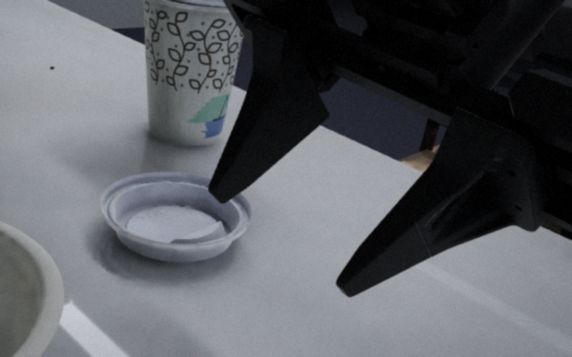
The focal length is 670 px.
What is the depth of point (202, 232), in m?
0.40
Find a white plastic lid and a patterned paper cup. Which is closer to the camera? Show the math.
White plastic lid: pixel (156, 203), depth ≈ 44.3 cm
Patterned paper cup: pixel (189, 95), depth ≈ 51.8 cm
Compare the depths: 44.3 < 51.8
Answer: white plastic lid
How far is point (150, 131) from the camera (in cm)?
55.1
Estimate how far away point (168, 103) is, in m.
0.52
